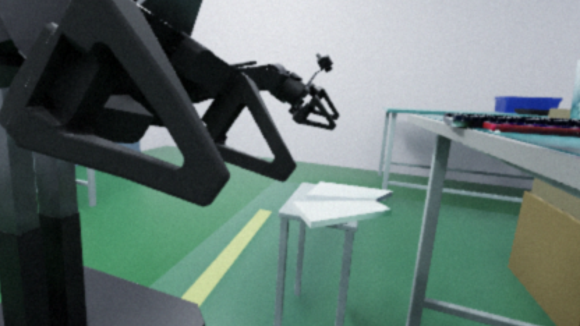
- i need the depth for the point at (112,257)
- Approximately 4.9 ft.
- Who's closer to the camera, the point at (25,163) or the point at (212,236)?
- the point at (25,163)
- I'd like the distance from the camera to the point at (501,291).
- Estimated at 5.5 ft.
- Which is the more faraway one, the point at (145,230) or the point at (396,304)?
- I'd go with the point at (145,230).
